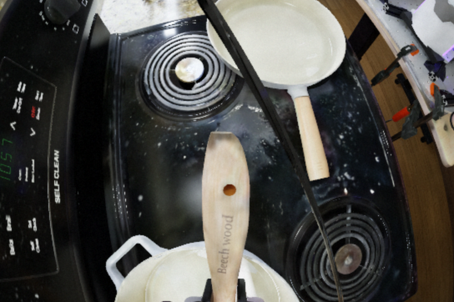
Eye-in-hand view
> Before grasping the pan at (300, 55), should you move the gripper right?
yep
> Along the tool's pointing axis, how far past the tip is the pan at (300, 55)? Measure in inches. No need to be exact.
approximately 9 inches
